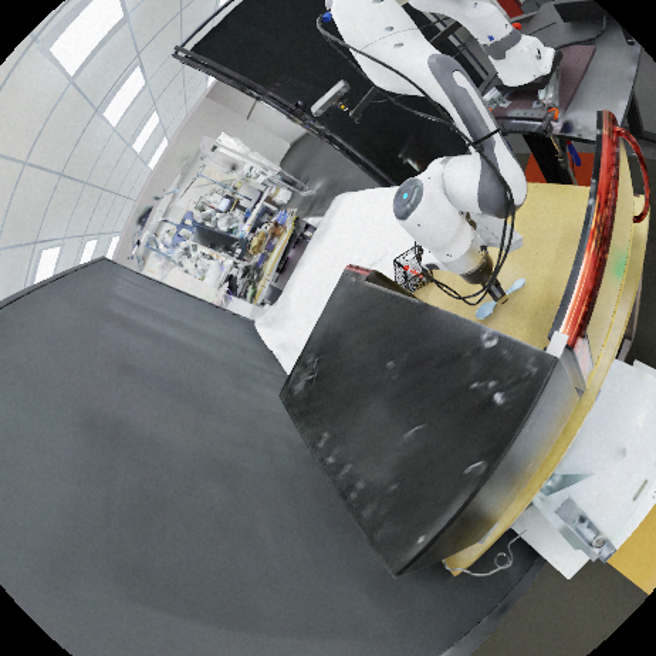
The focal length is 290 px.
Guess how far the point at (x=587, y=423) is from the lens. (Unit: mm)
Approximately 486 mm
depth of the point at (x=518, y=564)
(Unit: mm)
Approximately 505 mm
Tell me the distance from the viewpoint to the point at (x=220, y=621). (Unit: mm)
Approximately 206 mm
